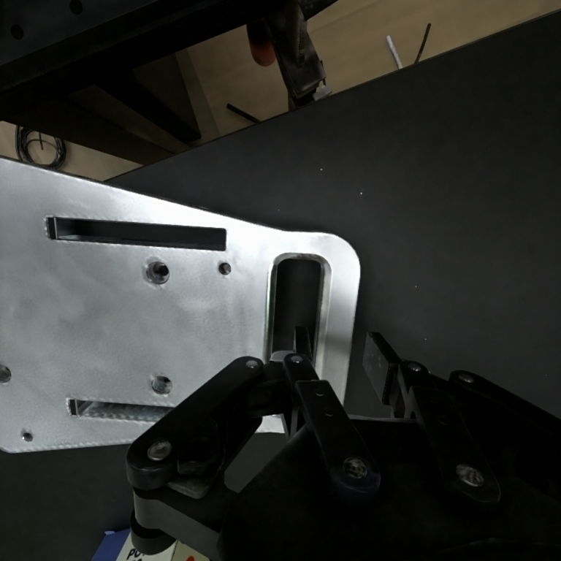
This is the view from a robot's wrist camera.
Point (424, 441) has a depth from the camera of 3.2 in.
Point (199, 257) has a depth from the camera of 6.2 in.
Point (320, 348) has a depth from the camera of 6.6 in.
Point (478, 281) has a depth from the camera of 7.0 in.
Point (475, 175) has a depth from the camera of 6.4 in.
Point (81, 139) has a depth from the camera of 14.7 in.
